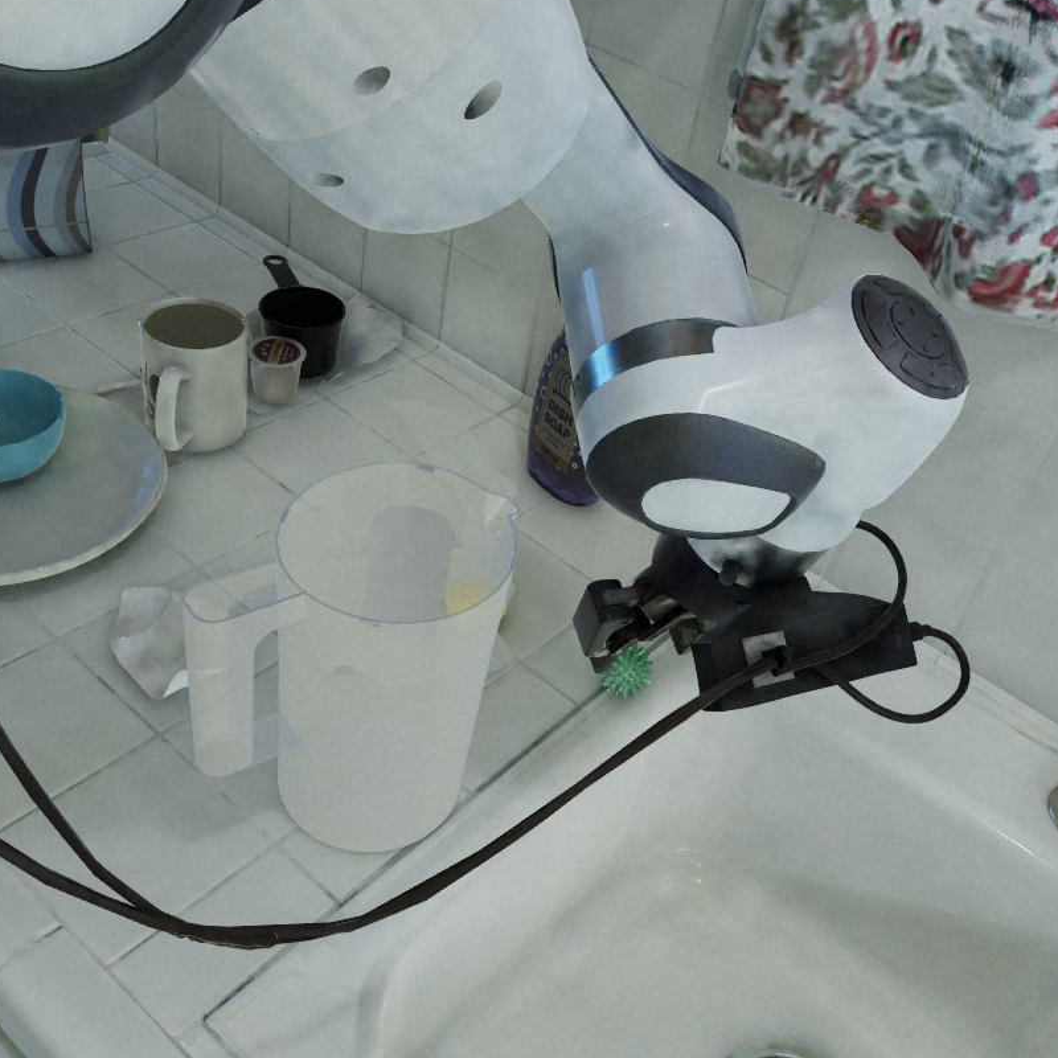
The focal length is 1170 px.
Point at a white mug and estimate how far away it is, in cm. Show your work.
Position in the image: (208, 335)
Edges: (193, 297), (193, 452)
Size in pixels = 452 - 297 = 155 px
Physical size ≈ 12.7 cm
Depth = focal length · physical size / size in pixels = 1170 · 12.7 / 155 = 95.9 cm
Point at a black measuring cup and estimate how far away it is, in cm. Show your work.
Position in the image: (320, 319)
Edges: (260, 314), (342, 323)
Size in pixels = √((342 - 260)² + (323 - 314)²) = 82 px
Physical size ≈ 7.1 cm
Depth = focal length · physical size / size in pixels = 1170 · 7.1 / 82 = 101.3 cm
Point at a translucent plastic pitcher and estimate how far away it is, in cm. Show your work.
Position in the image: (414, 585)
Edges: (291, 814), (377, 461)
Size in pixels = √((377 - 291)² + (814 - 461)²) = 363 px
Physical size ≈ 21.8 cm
Depth = focal length · physical size / size in pixels = 1170 · 21.8 / 363 = 70.3 cm
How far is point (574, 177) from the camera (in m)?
0.521
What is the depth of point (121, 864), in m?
0.669
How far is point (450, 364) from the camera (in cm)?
114.3
